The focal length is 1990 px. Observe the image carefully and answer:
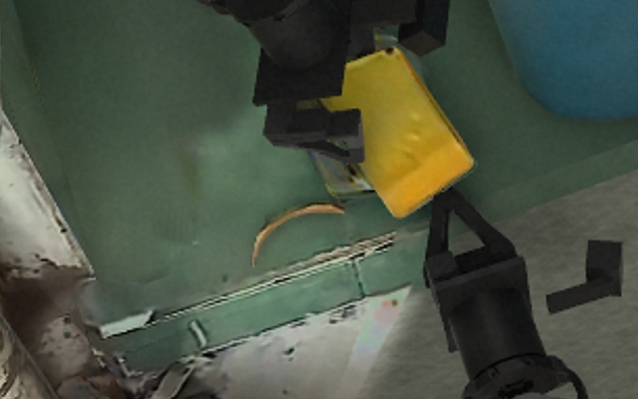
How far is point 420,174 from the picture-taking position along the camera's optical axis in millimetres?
1457

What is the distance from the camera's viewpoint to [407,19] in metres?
1.33

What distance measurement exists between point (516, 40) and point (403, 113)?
0.10m

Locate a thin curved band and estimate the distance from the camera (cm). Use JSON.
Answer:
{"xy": [320, 205], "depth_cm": 149.1}

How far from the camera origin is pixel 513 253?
1.41 m

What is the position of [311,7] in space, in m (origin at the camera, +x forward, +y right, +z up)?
(1.334, -0.005, 0.128)

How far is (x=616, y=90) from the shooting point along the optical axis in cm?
144.3

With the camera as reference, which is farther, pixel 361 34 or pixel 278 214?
pixel 278 214

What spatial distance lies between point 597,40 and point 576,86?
0.08 meters

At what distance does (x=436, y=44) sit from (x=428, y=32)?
0.043 ft

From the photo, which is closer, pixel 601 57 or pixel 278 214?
pixel 601 57

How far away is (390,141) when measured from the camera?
1463 millimetres

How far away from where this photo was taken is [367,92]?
1470 millimetres

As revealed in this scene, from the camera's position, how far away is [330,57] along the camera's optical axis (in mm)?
1364

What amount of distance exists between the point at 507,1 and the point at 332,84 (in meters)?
0.13

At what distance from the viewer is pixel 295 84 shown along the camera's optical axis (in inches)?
53.75

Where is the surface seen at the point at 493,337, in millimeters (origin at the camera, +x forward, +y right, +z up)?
(1374, 120, -95)
